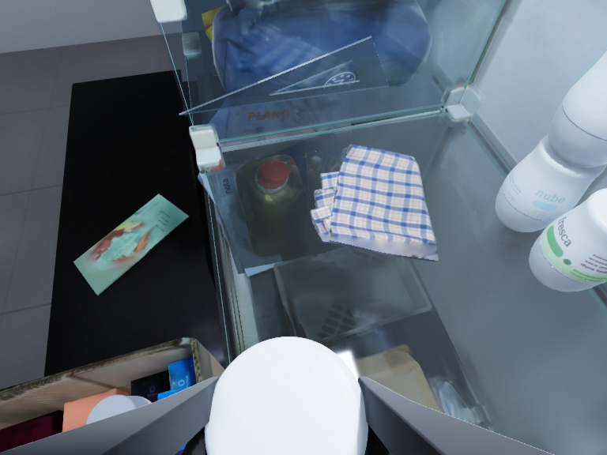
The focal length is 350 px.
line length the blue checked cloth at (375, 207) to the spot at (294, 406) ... 24.4 centimeters
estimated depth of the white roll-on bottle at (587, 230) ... 23.4 centimeters
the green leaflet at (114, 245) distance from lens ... 63.5 centimeters
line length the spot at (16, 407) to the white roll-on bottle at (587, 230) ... 58.1 centimeters
